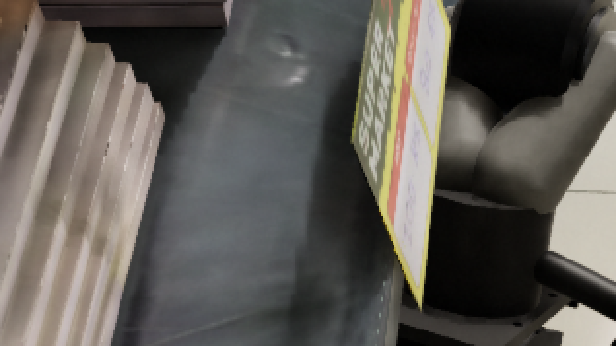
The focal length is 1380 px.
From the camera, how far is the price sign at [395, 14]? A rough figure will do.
about 36 cm

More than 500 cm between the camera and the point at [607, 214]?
no

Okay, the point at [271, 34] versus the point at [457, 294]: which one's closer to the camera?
the point at [271, 34]

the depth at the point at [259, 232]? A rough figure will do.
about 36 cm

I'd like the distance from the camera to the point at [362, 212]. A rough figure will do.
about 36 cm

